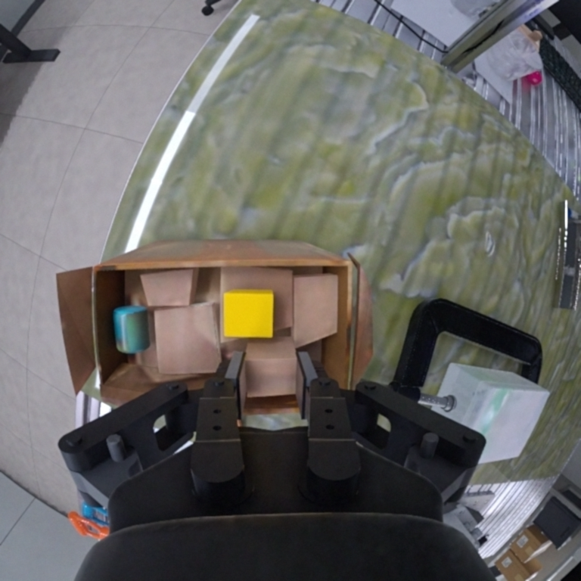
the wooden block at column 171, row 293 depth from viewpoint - 17 cm
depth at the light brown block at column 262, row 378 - 15 cm
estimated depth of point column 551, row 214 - 33 cm
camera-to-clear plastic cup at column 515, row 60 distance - 23 cm
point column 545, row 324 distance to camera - 35 cm
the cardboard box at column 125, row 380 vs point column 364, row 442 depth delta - 6 cm
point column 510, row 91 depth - 29 cm
